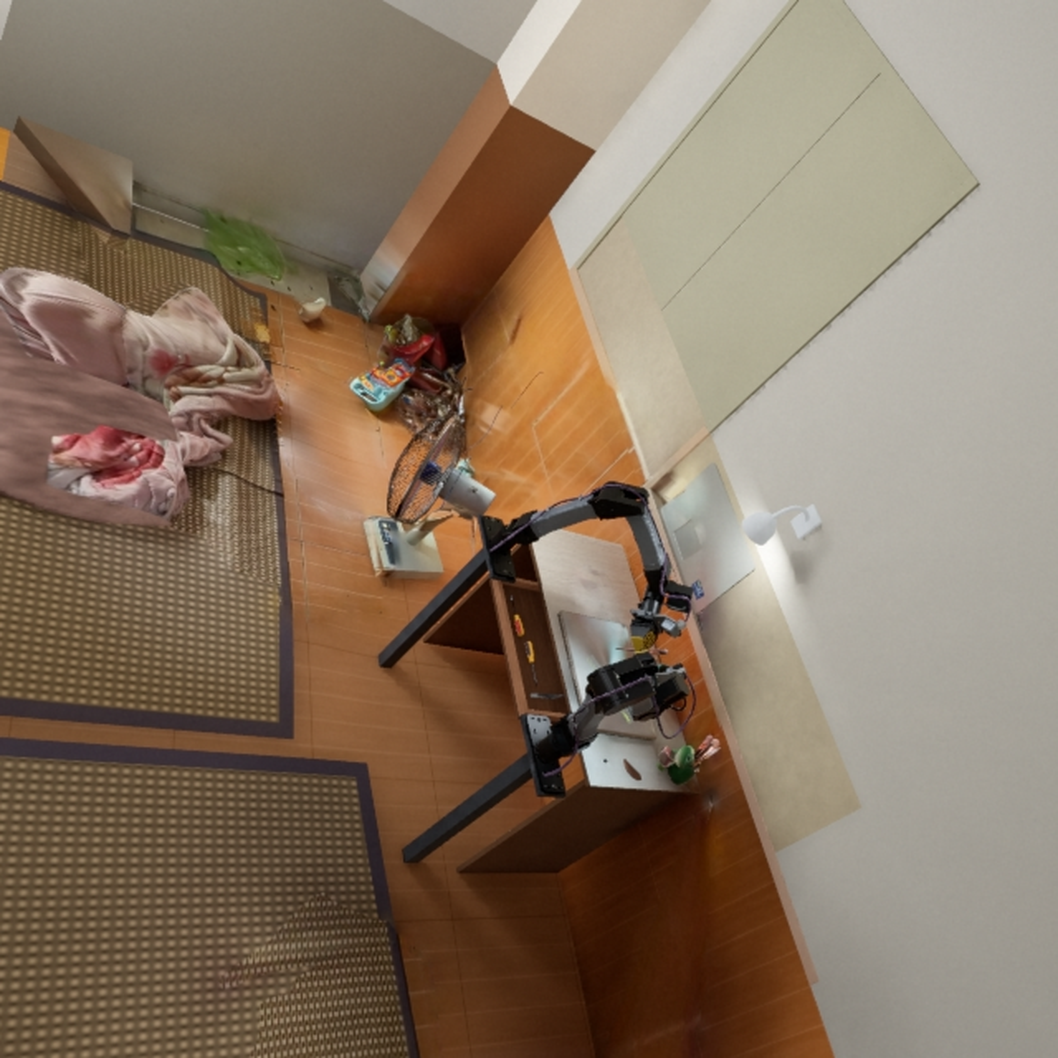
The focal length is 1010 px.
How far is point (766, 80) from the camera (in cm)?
306.2
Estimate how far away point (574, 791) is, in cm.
256.5
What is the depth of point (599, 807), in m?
2.70
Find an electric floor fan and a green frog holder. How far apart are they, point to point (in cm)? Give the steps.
Electric floor fan: at (410, 539), depth ≈ 348.6 cm
Green frog holder: at (680, 762), depth ≈ 263.3 cm
Difference in the image plane ≈ 98.8 cm
Depth difference = 348.6 - 263.3 = 85.3 cm
Total distance = √(difference in the image plane² + depth difference²) = √(98.8² + 85.3²) = 130.5 cm
